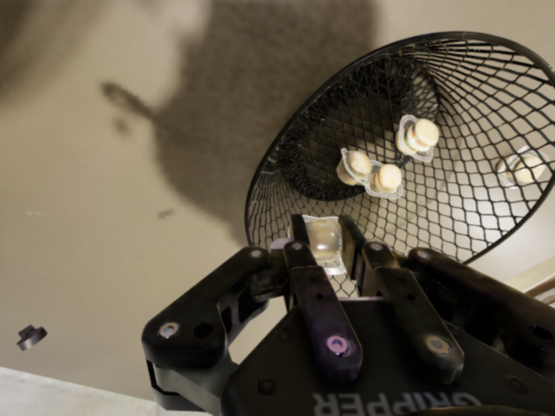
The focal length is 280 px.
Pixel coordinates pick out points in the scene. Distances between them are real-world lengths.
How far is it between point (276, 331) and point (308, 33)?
0.21 m

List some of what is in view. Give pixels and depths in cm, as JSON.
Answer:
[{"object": "black wire mesh basket", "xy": [421, 45], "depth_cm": 13.9}]

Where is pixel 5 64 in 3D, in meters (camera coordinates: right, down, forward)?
(-0.219, -0.115, 0.223)

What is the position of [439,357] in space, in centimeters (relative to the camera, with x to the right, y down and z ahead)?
(3.9, 3.6, 6.7)

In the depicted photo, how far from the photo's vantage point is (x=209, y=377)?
0.07m

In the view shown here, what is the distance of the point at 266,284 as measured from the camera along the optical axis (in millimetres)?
120

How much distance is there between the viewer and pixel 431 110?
246mm

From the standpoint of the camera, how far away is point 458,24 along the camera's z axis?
208mm

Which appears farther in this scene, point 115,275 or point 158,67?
point 115,275

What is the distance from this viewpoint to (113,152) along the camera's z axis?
26.8 centimetres

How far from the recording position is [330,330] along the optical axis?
75 millimetres

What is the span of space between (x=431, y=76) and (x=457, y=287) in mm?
192

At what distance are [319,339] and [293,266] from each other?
39 mm

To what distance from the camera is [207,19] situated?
0.673 ft

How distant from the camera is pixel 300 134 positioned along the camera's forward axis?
10.19 inches

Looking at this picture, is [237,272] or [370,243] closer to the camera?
[237,272]

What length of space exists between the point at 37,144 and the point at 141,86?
0.13m

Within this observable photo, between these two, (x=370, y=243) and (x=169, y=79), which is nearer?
(x=370, y=243)
